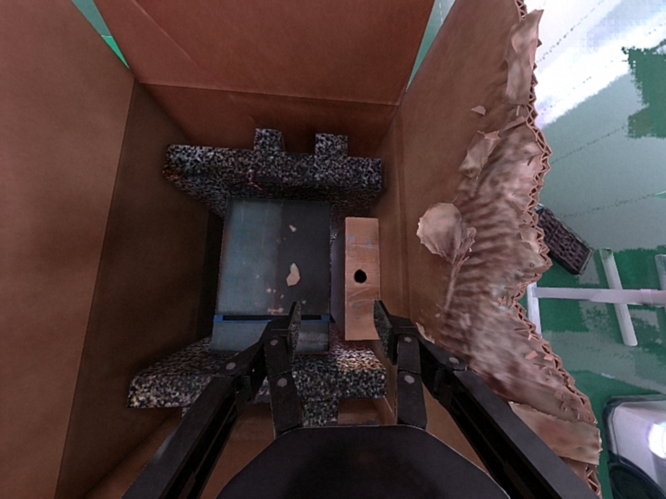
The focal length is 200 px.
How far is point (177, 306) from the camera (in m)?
0.296
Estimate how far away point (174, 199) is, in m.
0.284
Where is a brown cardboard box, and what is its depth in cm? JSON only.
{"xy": [355, 265], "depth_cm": 30.3}
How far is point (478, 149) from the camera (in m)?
0.117
